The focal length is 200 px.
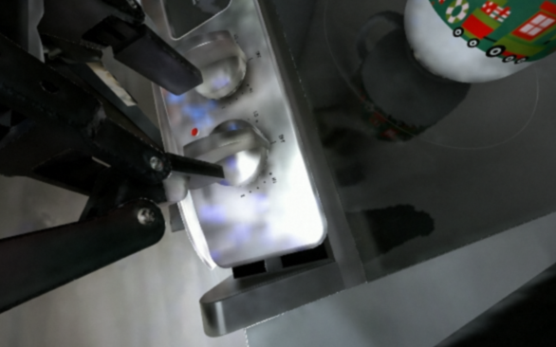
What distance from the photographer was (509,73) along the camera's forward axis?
15.2 cm

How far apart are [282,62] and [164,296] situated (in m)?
1.09

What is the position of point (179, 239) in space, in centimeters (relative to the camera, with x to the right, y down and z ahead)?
(-45.8, 30.7, 97.6)

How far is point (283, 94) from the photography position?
0.523ft

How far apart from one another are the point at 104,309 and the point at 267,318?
44.91 inches

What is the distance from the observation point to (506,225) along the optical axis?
0.15m

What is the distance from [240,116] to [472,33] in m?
0.17

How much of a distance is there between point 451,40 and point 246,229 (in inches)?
8.05

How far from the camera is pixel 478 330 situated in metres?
0.06

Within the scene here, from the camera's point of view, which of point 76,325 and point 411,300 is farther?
point 76,325

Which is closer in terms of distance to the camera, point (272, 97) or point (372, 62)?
point (272, 97)

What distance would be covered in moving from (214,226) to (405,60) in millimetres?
229

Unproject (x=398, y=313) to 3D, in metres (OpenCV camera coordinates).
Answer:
(0.081, 0.094, 0.134)

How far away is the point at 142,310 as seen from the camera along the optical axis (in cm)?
88.7

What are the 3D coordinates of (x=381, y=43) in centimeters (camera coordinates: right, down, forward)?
(10.0, -12.5, 19.1)

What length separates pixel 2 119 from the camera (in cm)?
18.5

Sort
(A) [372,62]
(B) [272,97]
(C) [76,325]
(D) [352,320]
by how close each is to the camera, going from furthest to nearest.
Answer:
(C) [76,325] → (A) [372,62] → (B) [272,97] → (D) [352,320]

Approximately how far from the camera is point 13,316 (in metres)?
0.84

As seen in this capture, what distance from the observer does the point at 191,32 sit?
0.20 meters

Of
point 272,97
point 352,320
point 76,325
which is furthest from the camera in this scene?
point 76,325

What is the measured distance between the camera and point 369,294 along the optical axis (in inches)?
5.32

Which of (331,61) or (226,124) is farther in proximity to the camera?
(331,61)

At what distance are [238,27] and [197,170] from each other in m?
0.16
